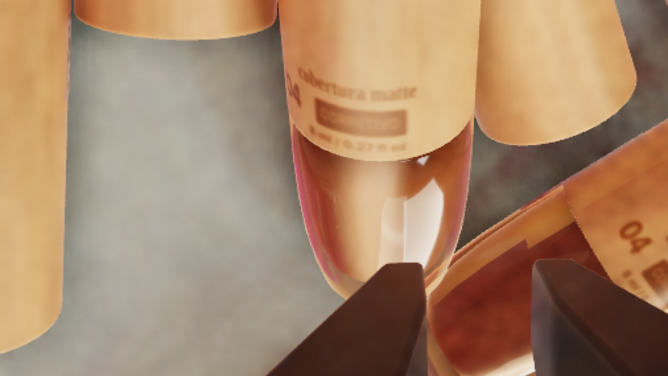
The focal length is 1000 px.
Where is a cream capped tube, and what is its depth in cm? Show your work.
Location: (404, 213)
Edge pixels: (301, 207), (467, 198)
Span in the image = √((467 − 301)² + (207 − 198)²) = 166 px
True span ≈ 2.5 cm
Depth = focal length × true span ÷ span in the image = 1000 × 2.5 ÷ 166 = 15.1 cm
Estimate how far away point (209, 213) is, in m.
0.17
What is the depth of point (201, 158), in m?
0.17
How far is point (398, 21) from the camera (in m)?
0.12
